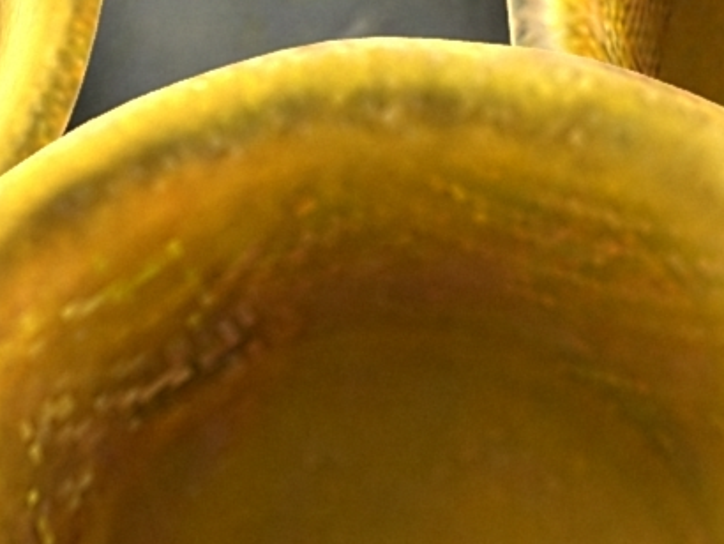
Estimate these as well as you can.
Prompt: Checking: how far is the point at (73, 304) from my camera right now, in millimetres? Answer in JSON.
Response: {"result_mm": 107}

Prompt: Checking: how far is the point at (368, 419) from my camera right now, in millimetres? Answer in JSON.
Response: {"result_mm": 119}

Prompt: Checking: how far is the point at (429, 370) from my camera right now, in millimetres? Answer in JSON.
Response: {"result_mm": 120}

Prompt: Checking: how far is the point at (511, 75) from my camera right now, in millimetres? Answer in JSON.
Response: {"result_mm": 108}

